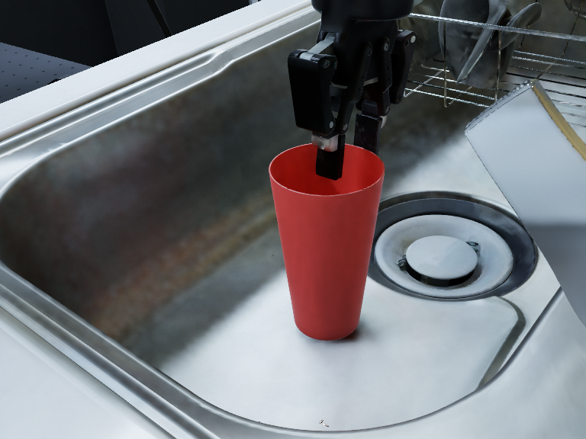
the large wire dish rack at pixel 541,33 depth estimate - 60.4 centimetres
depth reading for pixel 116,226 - 55.6 centimetres
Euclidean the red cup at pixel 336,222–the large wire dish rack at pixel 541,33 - 30.8 centimetres
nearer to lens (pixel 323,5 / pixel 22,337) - Pixel 22,337
